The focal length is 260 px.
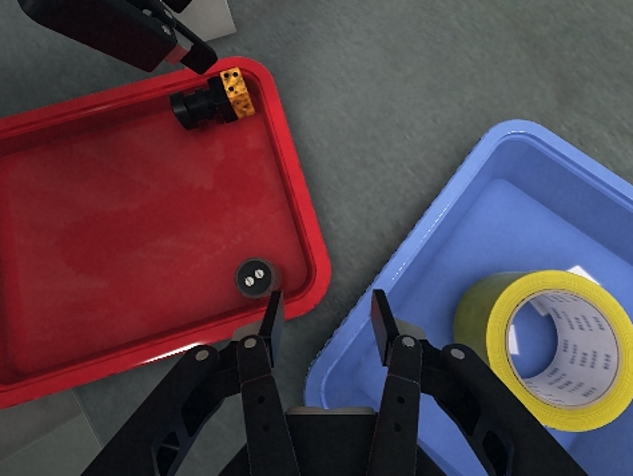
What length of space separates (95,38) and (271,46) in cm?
20.4

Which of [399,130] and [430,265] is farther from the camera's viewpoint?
[399,130]

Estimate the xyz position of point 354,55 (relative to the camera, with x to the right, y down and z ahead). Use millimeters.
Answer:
(43, -201, 286)

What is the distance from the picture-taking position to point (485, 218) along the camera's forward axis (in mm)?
250

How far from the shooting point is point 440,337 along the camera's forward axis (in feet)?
0.769

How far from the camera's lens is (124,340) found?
244 millimetres

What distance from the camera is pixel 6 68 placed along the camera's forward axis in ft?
0.969

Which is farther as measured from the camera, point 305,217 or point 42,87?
point 42,87

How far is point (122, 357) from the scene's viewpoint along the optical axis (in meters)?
0.220

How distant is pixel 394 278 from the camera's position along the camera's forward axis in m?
0.211

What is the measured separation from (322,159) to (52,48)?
32.7cm

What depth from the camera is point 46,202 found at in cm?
26.7

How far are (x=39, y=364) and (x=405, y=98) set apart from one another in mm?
436

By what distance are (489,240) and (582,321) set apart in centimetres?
9.1

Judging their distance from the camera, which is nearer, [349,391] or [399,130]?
[349,391]

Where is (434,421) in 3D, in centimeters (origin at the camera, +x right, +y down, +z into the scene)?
(10.3, 16.0, 22.4)

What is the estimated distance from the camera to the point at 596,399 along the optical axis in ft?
0.574

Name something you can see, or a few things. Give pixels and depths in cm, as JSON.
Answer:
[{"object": "yellow tape", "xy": [578, 399], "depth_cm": 18.1}]
